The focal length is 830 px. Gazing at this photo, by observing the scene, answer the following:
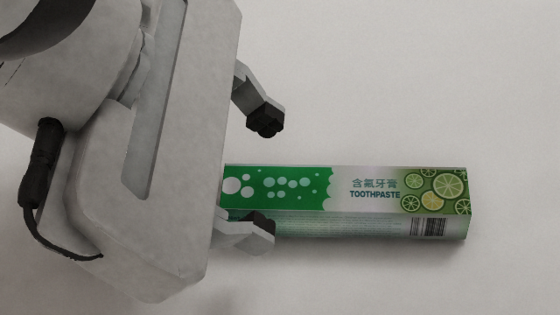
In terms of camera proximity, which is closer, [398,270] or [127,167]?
[127,167]

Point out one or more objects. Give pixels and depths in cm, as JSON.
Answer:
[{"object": "long box", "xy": [314, 194], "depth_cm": 47.5}]

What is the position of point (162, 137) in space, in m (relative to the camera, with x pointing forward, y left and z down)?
(0.407, 0.057, -0.010)

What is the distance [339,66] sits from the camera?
1.905 feet

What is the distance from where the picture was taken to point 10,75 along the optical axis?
1.202 ft

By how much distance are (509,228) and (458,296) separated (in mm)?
57

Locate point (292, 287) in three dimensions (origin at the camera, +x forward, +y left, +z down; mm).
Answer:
(468, -7, 73)

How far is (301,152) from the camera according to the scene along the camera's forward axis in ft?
1.74

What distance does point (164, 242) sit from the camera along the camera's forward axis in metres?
0.38

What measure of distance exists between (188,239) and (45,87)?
94 millimetres

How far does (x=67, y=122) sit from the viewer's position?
385 mm

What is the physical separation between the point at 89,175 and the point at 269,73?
0.777 ft

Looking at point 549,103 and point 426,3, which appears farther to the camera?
point 426,3

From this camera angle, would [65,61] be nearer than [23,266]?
Yes

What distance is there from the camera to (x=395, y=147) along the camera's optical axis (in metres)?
0.53

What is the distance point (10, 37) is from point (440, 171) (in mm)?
288

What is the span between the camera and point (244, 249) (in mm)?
447

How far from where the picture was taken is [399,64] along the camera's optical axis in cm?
58.0
